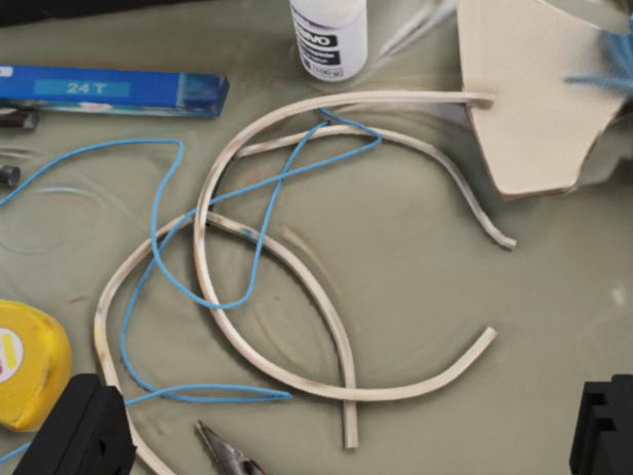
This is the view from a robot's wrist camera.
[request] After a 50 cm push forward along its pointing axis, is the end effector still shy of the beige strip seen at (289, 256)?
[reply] no
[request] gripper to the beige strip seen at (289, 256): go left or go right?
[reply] left
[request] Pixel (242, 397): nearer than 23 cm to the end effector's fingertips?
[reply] no
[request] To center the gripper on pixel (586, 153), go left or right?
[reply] right
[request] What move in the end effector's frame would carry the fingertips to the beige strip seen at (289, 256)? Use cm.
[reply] left: 6.6 / down: 21.0 / forward: 32.5
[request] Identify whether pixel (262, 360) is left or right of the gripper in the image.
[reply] left
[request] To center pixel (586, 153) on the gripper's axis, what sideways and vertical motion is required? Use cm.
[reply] right: 13.2 / down: 14.2
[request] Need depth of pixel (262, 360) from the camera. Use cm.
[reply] 46.0
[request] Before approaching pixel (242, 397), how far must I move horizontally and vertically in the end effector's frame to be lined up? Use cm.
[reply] left: 9.4 / down: 27.5
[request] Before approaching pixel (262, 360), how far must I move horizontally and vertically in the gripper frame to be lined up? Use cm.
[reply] left: 8.1 / down: 25.3
